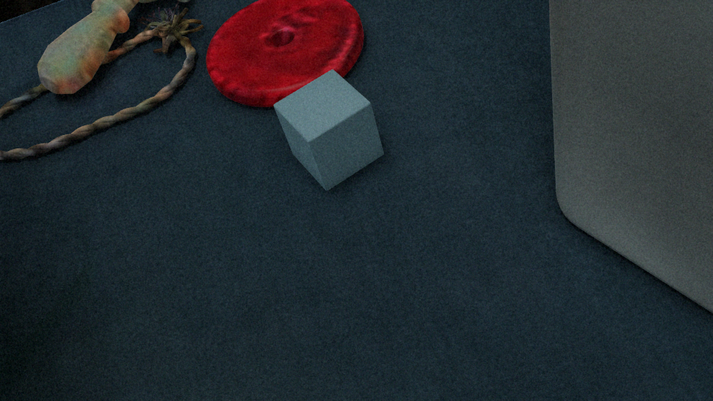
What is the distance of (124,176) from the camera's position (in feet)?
1.316

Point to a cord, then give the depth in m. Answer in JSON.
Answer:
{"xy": [167, 26], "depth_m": 0.467}

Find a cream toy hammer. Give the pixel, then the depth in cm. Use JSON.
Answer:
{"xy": [80, 47], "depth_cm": 44.3}

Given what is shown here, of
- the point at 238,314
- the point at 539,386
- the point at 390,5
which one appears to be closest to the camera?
the point at 539,386

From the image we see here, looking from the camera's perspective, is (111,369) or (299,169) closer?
(111,369)

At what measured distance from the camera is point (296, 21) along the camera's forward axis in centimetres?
43.7

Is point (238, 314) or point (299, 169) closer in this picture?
point (238, 314)

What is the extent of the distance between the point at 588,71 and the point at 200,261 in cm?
20.2

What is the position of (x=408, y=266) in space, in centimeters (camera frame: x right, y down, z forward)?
(2.3, 3.0, 32.5)

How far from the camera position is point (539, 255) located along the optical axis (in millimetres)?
315

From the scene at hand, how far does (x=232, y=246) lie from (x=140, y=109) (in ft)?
0.411

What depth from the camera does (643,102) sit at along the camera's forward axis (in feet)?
0.760

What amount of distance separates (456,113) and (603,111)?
13.4 centimetres

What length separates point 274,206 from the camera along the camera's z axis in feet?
1.195

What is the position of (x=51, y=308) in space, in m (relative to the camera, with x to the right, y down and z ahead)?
(-0.149, 0.052, 0.353)

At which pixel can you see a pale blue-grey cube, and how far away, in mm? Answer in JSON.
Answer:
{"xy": [347, 140], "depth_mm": 349}

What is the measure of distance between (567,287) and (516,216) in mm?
43

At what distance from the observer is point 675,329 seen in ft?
0.924

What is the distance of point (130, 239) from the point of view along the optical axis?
370 millimetres

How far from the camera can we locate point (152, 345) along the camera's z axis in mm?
327
